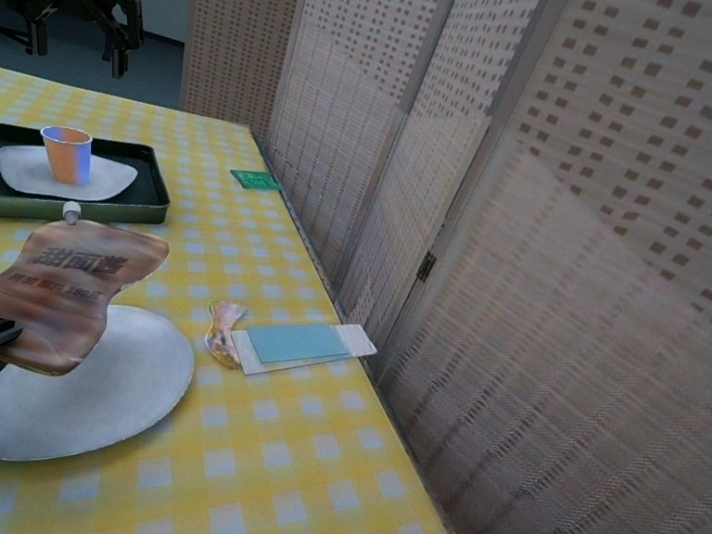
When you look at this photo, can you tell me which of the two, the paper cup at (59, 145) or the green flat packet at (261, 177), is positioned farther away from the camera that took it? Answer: green flat packet
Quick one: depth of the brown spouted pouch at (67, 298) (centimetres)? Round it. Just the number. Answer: 31
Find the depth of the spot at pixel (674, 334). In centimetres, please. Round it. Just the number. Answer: 44
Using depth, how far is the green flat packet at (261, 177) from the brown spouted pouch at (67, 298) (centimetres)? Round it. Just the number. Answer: 72
